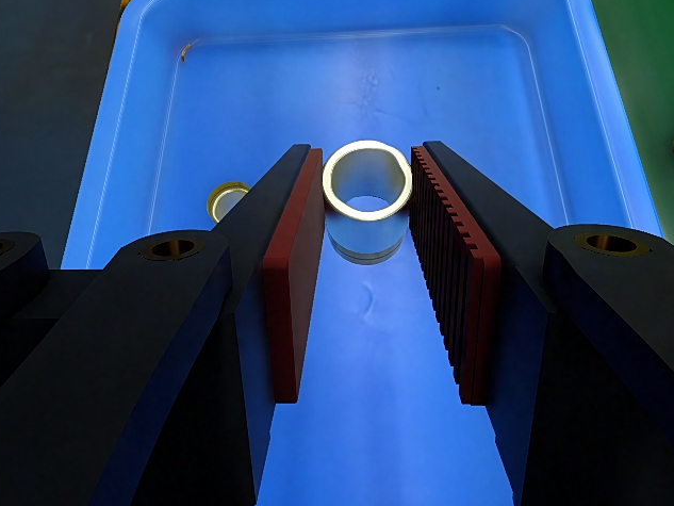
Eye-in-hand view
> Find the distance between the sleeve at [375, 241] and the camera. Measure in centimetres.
12.8
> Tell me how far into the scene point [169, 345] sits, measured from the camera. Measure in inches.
1.3
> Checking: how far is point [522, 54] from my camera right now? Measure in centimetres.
29.1
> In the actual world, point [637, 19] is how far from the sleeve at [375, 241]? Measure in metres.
0.295
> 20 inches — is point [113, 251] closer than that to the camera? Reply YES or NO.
YES
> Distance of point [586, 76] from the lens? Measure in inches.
9.7
